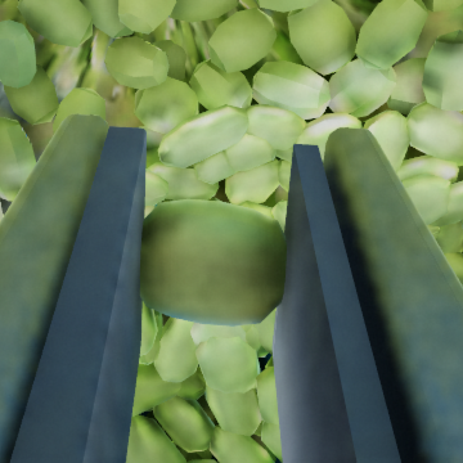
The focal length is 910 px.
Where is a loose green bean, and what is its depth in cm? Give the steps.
Location: (192, 279)
Edges: (208, 323), (217, 200)
Size in the image = √((217 - 208)² + (323 - 200)²) = 123 px
Physical size ≈ 1.0 cm
Depth = focal length × physical size / size in the image = 910 × 1.0 / 123 = 7.4 cm
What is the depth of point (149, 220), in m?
0.075
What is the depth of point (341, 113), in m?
0.166
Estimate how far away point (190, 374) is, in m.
0.181
